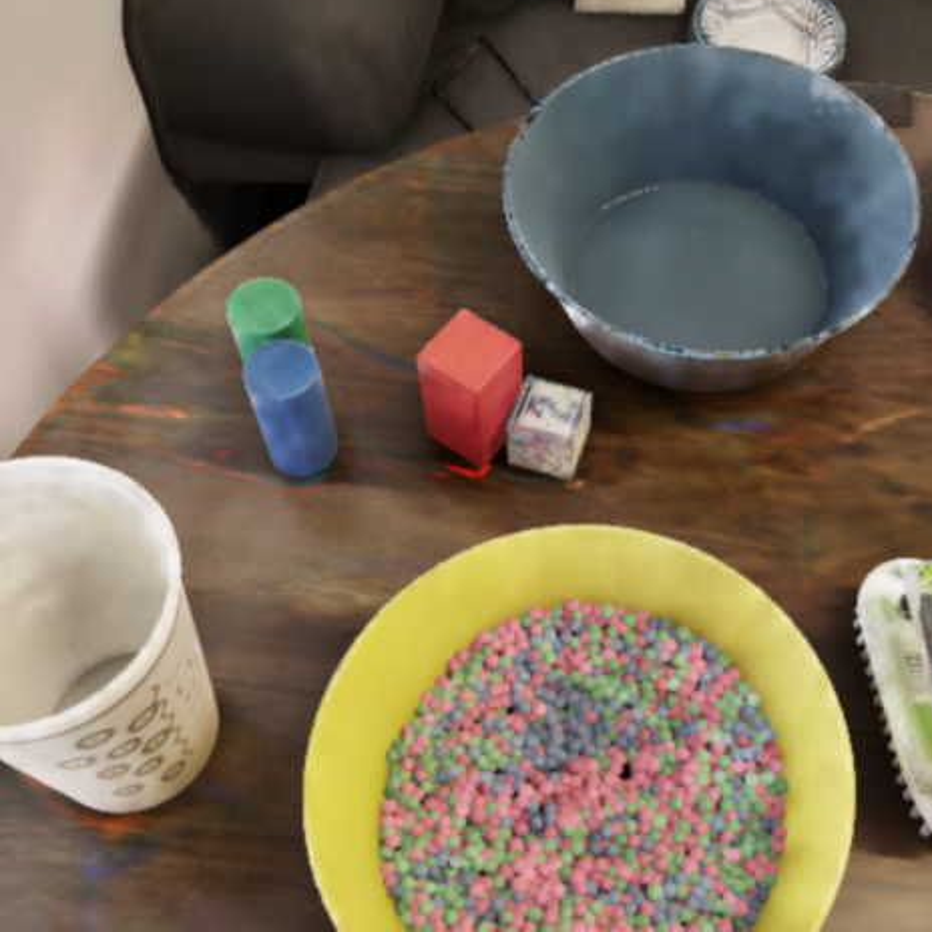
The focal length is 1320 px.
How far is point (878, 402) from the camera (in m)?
0.581
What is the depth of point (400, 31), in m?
1.494
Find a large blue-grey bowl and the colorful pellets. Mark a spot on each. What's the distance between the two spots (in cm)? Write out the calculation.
Large blue-grey bowl: pixel (782, 219), depth ≈ 63.0 cm
Colorful pellets: pixel (605, 908), depth ≈ 43.1 cm
Offset in the image plane ≈ 27.2 cm
Depth offset = 63.0 − 43.1 = 19.9 cm
Total distance = √(offset in the image plane² + depth offset²) = √(27.2² + 19.9²) = 33.7 cm
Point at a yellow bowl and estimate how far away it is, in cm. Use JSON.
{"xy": [412, 647], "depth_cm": 45.9}
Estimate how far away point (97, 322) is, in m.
1.455
